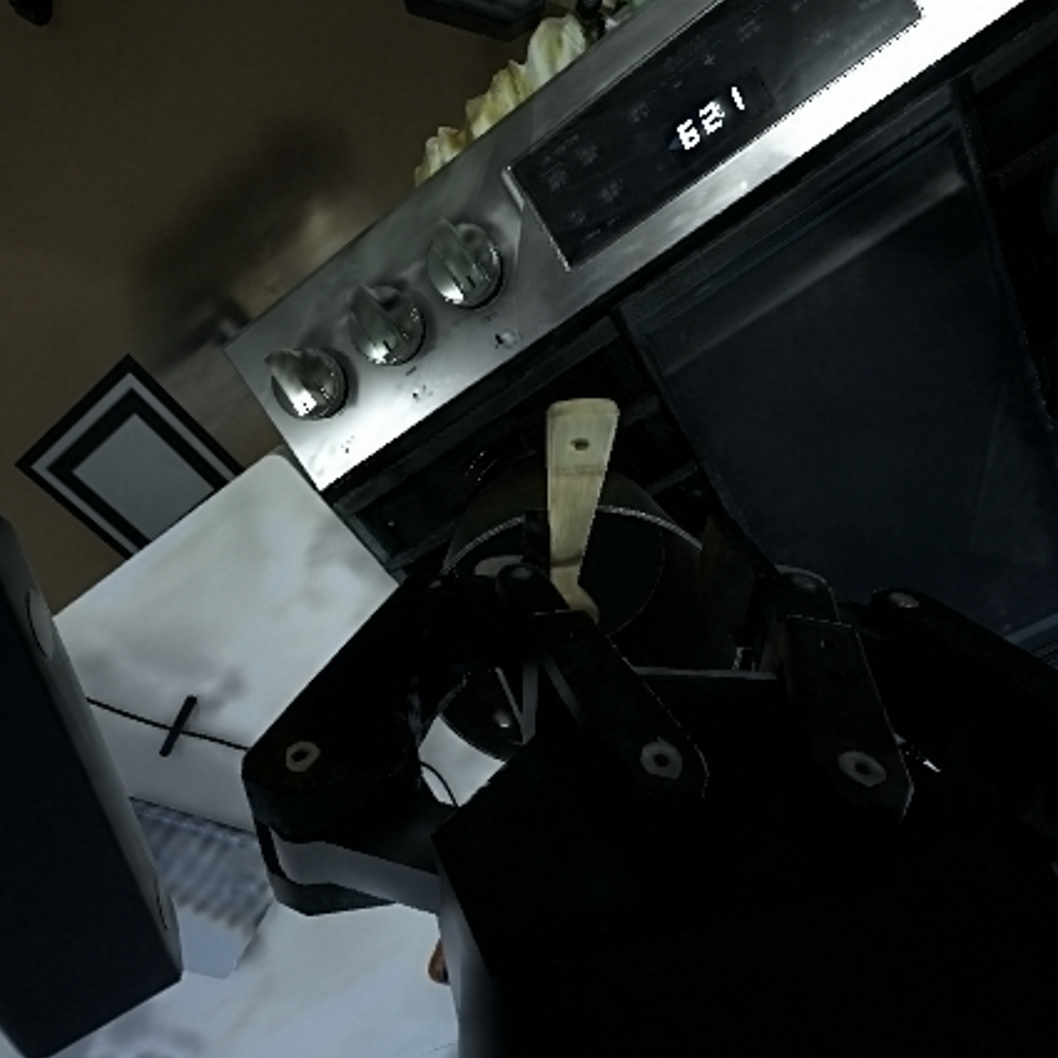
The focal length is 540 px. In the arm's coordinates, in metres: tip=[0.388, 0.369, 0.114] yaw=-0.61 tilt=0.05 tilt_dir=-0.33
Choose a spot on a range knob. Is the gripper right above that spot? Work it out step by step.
Range knob: pixel (309, 399)
Going straight down, the gripper lands at: (587, 470)
Error right in the image ≈ -0.170 m
Error up in the image ≈ -0.003 m
Image right, in the arm's axes = (cos(yaw), sin(yaw)) = (cos(-0.61), sin(-0.61)) = (0.820, -0.573)
Image up, in the arm's axes = (-sin(yaw), cos(yaw)) = (0.573, 0.820)
Move = error right × image right + error up × image up = -0.170 × (0.820, -0.573) + (-0.003) × (0.573, 0.820) = (-0.141, 0.095) m
New position = tip + move = (0.388, 0.369) + (-0.141, 0.095) = (0.247, 0.464) m
Distance to move = √((-0.141)² + 0.095²) = 0.170 m
Lined up (within 0.02 m)? 0.170 ≥ 0.02, so no
